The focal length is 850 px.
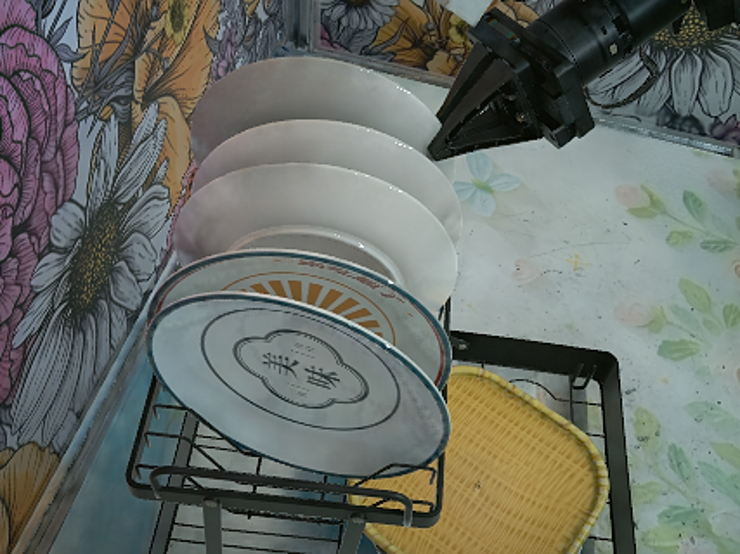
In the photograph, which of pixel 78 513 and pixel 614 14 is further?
pixel 78 513

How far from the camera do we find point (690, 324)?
3.146ft

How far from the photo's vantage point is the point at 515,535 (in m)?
0.73

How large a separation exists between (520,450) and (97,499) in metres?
0.39

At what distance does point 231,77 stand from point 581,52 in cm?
23.6

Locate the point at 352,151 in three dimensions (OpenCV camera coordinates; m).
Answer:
(-0.011, -0.082, 0.553)

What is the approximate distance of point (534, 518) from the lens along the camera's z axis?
0.74 m

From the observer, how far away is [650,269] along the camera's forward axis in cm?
100.4

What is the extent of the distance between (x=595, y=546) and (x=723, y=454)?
17.9cm

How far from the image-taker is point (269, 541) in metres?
0.78

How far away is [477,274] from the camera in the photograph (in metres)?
0.98

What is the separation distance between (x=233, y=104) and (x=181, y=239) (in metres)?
0.10

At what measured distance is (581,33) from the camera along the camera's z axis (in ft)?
1.86

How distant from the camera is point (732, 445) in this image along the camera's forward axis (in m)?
0.87

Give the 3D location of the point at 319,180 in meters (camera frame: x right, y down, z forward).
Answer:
(-0.031, -0.059, 0.524)

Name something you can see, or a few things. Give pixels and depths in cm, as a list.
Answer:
- black wire dish rack [300,508]: 54.4 cm
- white plate [333,369]: 53.1 cm

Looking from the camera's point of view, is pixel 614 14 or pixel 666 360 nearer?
pixel 614 14
